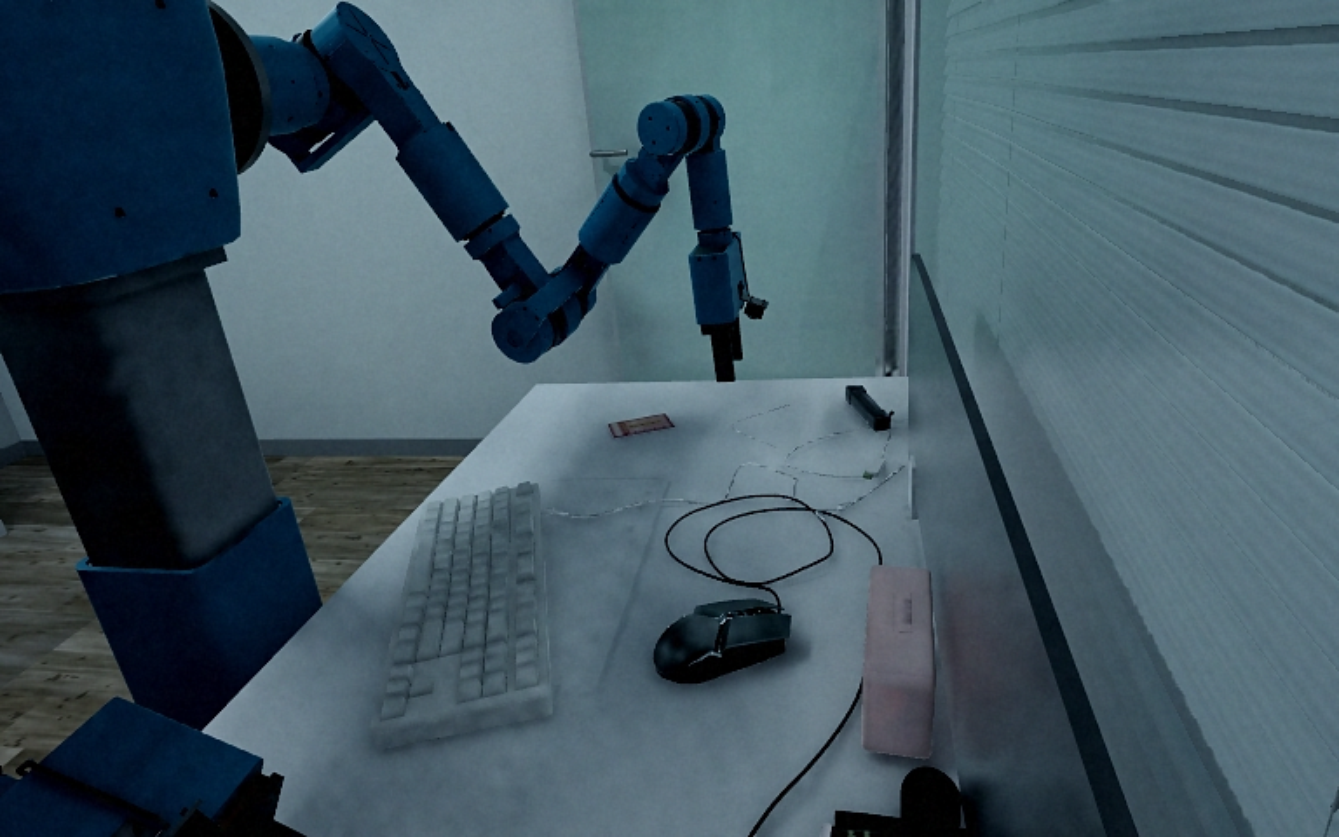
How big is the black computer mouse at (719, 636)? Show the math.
Real size ≈ 11.9 cm
Endpoints: (653, 660), (787, 613)
Size in the image = √((787 - 653)² + (660 - 613)²) = 142 px
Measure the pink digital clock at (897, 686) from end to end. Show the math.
Real size ≈ 14.1 cm
Endpoints: (894, 754), (905, 567)
Size in the image = √((905 - 894)² + (754 - 567)²) = 187 px
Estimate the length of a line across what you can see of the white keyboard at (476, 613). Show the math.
Real size ≈ 14.1 cm
Endpoints: (396, 618), (547, 610)
Size in the image = √((547 - 396)² + (618 - 610)²) = 151 px
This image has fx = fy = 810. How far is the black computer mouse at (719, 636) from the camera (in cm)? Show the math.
Distance from the camera = focal length · real size / size in the image = 810 · 11.9 / 142 = 67.9 cm
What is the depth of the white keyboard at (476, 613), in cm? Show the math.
Distance from the camera = focal length · real size / size in the image = 810 · 14.1 / 151 = 75.6 cm
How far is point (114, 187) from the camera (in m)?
0.60
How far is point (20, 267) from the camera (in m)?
0.58
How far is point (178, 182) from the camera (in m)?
0.66
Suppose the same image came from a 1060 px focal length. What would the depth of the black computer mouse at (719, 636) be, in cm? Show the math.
Distance from the camera = focal length · real size / size in the image = 1060 · 11.9 / 142 = 88.8 cm
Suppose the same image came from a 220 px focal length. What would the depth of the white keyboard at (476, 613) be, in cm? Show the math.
Distance from the camera = focal length · real size / size in the image = 220 · 14.1 / 151 = 20.5 cm
